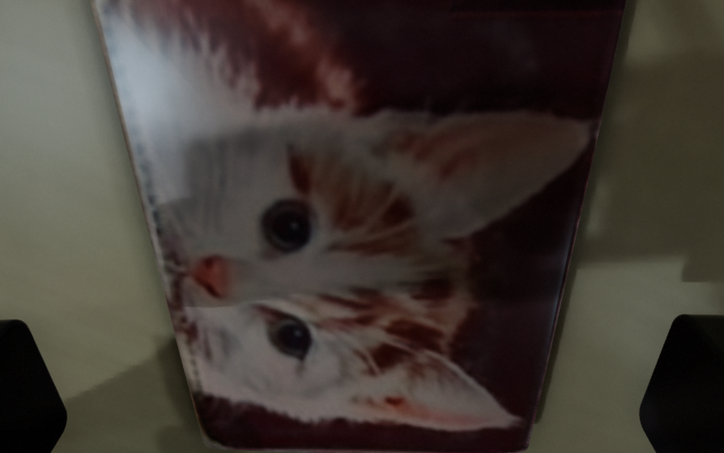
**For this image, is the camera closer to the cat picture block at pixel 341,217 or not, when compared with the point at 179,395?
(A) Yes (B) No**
A

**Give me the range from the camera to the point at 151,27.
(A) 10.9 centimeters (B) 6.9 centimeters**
B

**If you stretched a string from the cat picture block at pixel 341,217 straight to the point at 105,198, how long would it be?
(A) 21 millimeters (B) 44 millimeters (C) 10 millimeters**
B

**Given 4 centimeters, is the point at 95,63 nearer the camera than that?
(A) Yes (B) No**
B

